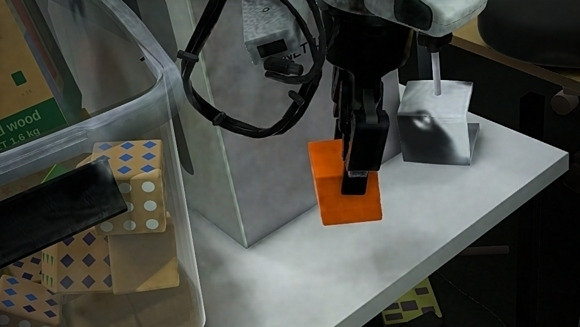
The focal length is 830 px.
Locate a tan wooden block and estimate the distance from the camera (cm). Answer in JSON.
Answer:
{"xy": [167, 272], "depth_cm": 69.6}

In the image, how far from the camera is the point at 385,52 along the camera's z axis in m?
0.642

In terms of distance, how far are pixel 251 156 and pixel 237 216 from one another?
0.217 feet

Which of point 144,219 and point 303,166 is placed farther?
point 303,166

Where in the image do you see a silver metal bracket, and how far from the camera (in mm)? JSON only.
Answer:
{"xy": [432, 128], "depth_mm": 911}

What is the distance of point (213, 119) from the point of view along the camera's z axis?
0.659 m

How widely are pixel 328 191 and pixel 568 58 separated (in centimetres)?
33.0

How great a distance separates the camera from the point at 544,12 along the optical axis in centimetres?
88.0

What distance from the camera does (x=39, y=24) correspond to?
847 millimetres

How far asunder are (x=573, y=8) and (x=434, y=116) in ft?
0.600

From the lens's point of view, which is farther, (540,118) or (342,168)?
(540,118)

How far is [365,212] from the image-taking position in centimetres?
74.3

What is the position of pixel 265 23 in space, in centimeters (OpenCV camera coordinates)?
(-1.7, -10.1, 59.7)

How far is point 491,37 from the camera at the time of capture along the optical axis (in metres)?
0.922

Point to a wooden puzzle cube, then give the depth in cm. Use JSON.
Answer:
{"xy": [147, 189], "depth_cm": 63.8}

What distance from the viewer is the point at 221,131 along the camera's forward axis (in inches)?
30.94

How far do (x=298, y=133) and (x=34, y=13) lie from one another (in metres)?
0.295

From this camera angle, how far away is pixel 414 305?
1.668 metres

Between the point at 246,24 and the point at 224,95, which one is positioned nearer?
the point at 246,24

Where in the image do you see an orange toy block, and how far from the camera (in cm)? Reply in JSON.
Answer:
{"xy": [323, 153], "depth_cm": 74.7}

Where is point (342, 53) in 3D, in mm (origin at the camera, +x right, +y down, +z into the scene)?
(41, -86, 647)
